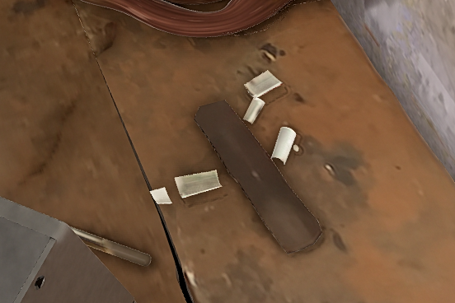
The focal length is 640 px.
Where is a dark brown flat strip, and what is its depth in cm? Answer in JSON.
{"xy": [279, 194], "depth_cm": 40.8}
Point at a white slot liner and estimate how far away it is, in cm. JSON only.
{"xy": [251, 116], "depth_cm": 43.6}
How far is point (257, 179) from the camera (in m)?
0.414
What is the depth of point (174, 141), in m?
0.434
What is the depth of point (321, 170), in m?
0.418
